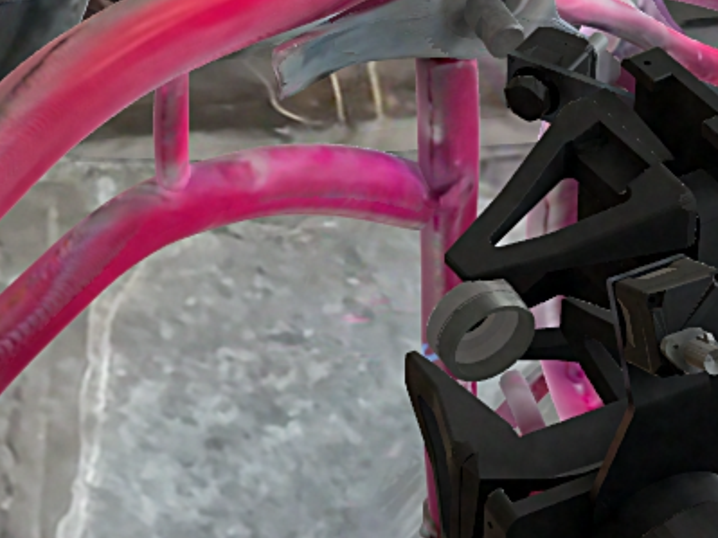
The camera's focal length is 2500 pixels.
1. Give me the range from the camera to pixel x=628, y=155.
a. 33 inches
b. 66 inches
a.
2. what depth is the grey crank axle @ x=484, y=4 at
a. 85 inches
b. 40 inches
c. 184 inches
b.
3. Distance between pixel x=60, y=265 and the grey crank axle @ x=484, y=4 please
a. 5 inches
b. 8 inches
b.
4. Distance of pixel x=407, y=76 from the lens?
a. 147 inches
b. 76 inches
b.
